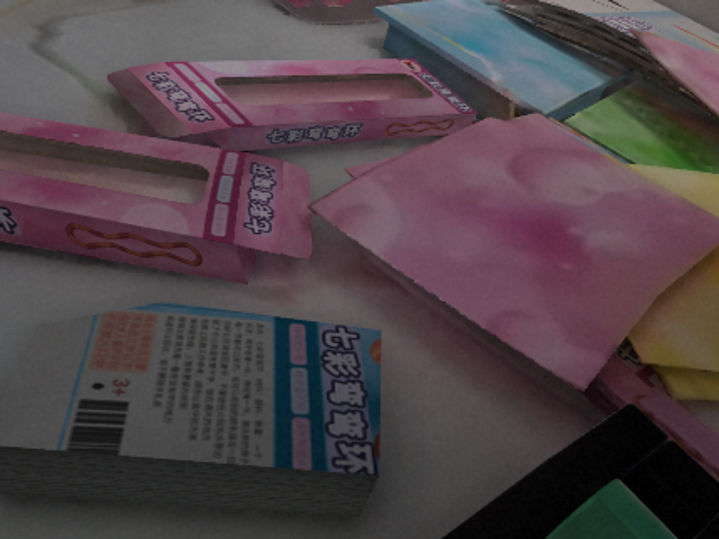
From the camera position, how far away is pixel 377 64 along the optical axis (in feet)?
1.523

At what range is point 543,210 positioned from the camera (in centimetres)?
34.2

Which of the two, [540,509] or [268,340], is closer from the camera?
[540,509]

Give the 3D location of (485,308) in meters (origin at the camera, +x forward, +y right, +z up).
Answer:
(0.277, 0.056, -0.017)

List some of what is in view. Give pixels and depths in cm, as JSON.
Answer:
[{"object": "empty pink window box", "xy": [74, 201], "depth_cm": 27.8}, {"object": "pink sheet", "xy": [525, 235], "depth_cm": 32.2}, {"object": "blue printed block", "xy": [304, 409], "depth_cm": 21.7}]

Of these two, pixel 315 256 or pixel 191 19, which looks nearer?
pixel 315 256

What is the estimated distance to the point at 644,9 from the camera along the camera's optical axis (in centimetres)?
69.1

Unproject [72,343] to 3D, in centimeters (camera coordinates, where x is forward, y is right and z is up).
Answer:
(21.6, -9.4, -2.5)

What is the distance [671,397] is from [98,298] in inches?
9.57

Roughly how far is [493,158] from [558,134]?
0.064m

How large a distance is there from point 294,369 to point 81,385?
69mm

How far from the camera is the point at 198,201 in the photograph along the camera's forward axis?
300 mm

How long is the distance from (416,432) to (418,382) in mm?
26

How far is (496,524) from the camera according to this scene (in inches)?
6.67

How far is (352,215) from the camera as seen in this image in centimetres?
30.7

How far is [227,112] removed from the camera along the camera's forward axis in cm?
36.4

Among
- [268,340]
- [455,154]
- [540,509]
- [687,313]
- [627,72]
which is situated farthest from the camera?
[627,72]

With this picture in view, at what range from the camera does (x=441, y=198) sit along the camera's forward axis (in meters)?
0.331
